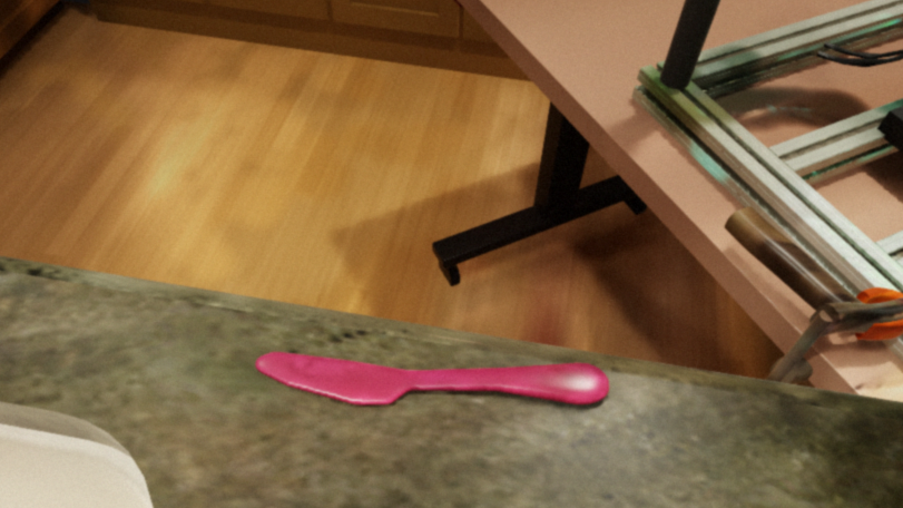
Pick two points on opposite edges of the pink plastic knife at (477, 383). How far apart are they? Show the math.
True size ≈ 16.3 cm
Edge pixels: (267, 376), (608, 388)
Apparent size = √((608 − 267)² + (388 − 376)²) = 341 px
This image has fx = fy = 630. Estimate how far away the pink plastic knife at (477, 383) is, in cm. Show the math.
Distance = focal length × true size ÷ apparent size = 630 × 16.3 ÷ 341 = 30.1 cm
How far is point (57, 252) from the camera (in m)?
1.526
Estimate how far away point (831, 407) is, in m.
0.304
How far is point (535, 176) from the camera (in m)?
1.706
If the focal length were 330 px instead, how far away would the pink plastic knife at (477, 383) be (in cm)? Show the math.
Distance = focal length × true size ÷ apparent size = 330 × 16.3 ÷ 341 = 15.8 cm
